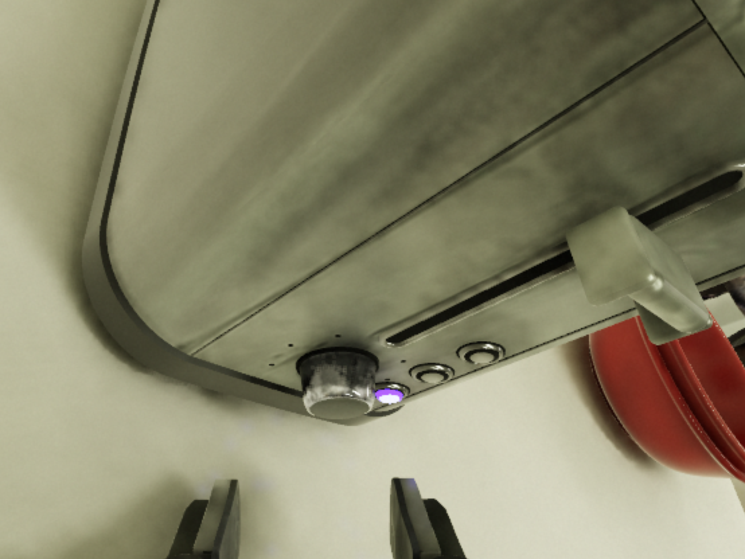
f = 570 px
How far up or down in the gripper frame must the TCP shift to be aligned with point (266, 550)? A rough figure will do.
Answer: Should be 3 cm down.
How far must the arm move sideways so the gripper is aligned with the red bowl at (648, 391)? A rough figure will do.
Answer: Approximately 22 cm to the right.
Please say distance from gripper finger tip until point (209, 483). A rough figure will do.
Answer: roughly 4 cm
How far away along the pointing direction is the red bowl at (648, 391) from the gripper fingertips? A rough figure will do.
Answer: Around 20 cm forward.
